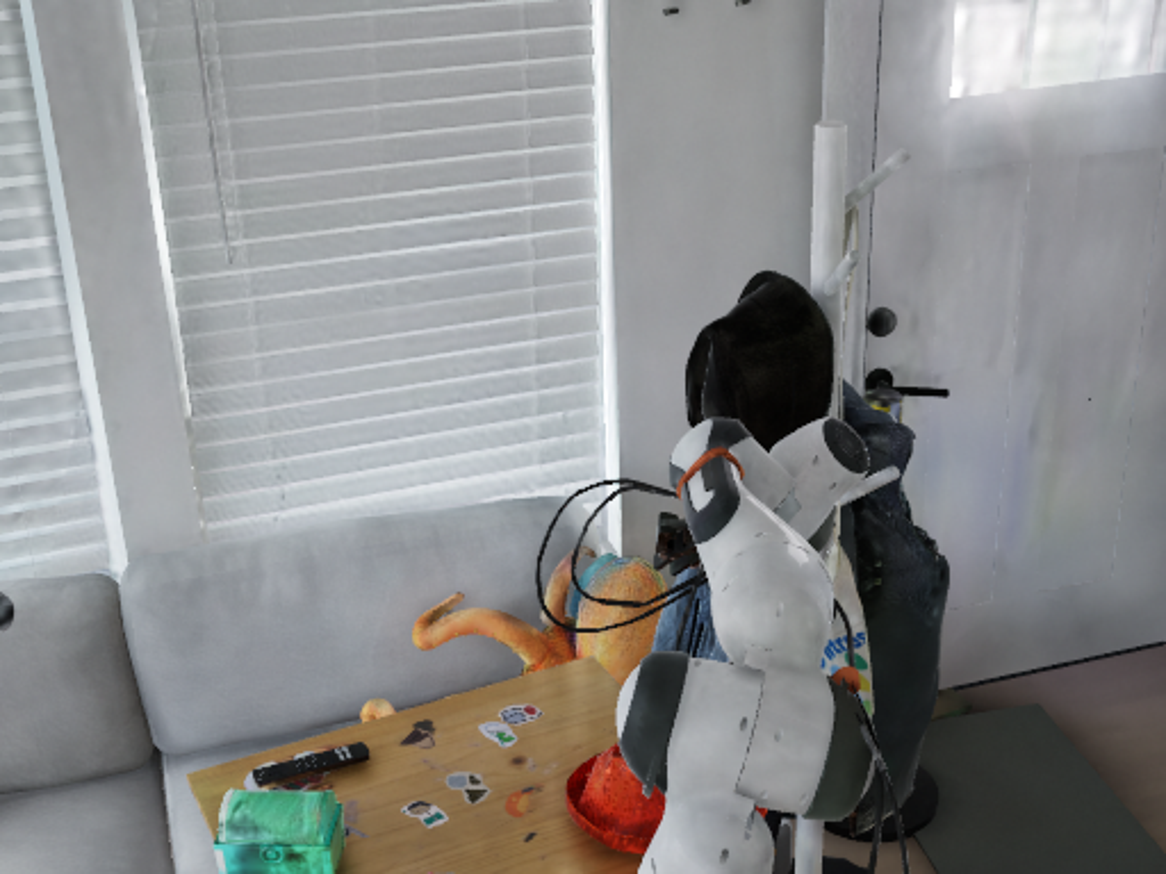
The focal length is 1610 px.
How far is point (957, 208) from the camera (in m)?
3.364
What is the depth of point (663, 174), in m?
3.134
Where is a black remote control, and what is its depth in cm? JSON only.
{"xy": [333, 756], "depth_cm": 213.4}
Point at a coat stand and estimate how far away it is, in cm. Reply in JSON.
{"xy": [830, 281], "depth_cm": 198.6}
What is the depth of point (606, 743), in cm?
217.0
